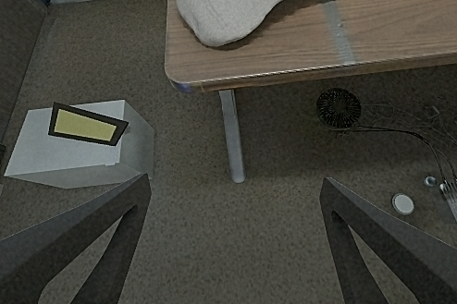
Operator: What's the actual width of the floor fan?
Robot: approx. 213 mm
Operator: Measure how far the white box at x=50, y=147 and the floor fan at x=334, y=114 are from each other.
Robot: approx. 1177 mm
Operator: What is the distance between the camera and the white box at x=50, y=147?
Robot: approx. 872 mm
